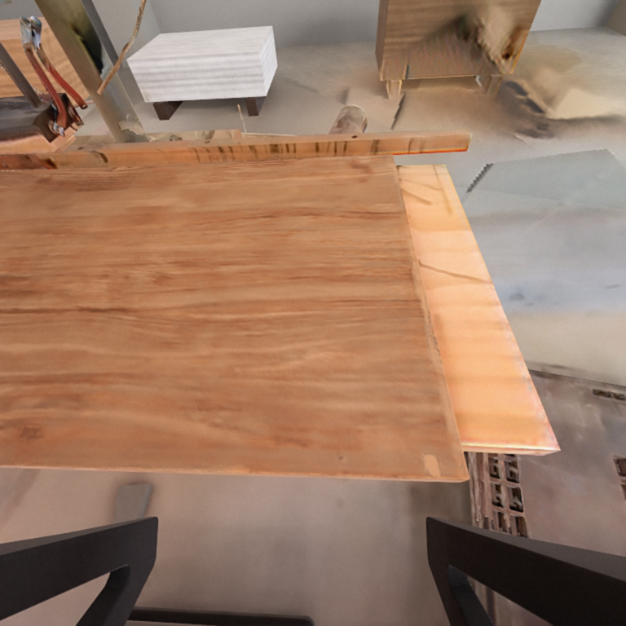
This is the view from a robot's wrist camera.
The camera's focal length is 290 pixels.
does the spot at (538, 485) exceed 160 cm in distance from the camera
Return a boolean. False
Are the camera and the spot at (205, 196) separated by more than 50 cm? Return a boolean. False
Depth reading at the spot at (612, 269) in cm? 125.7 cm.
Compute the norm of the vector from the spot at (525, 305) to the spot at (125, 351). Measure in cm. 138.6 cm.
Given the spot at (59, 606) and the spot at (233, 297), return the one farther from the camera. The spot at (59, 606).
Tell me the distance from the camera to the spot at (125, 351). Measure in cm. 21.0 cm.
Depth to the spot at (525, 305), please. Measure in cm. 118.0 cm.
What distance separates the spot at (612, 269) from the spot at (205, 196) in cm? 168.7 cm.
